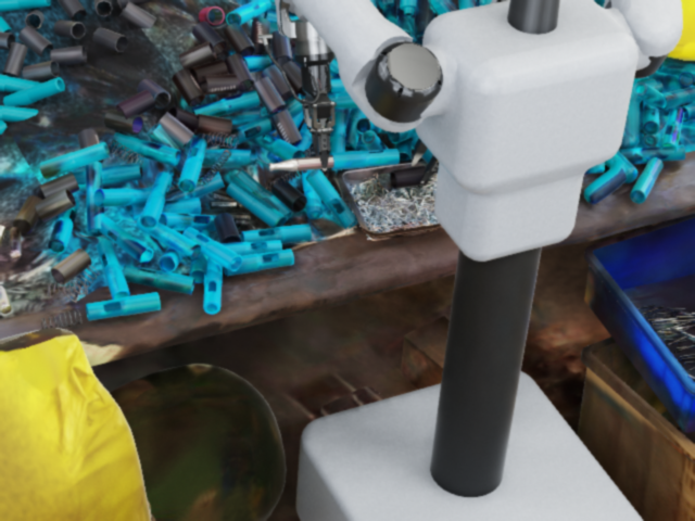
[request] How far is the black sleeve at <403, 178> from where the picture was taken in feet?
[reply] 10.4 feet
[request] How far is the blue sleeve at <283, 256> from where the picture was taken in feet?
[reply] 10.0 feet
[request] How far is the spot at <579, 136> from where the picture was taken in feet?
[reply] 8.8 feet
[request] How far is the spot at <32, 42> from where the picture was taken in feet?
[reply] 11.0 feet
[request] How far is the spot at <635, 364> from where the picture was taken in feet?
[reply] 11.1 feet
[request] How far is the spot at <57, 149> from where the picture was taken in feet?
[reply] 10.4 feet
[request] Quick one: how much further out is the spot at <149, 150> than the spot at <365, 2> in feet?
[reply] 1.6 feet
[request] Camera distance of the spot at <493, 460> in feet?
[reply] 10.2 feet
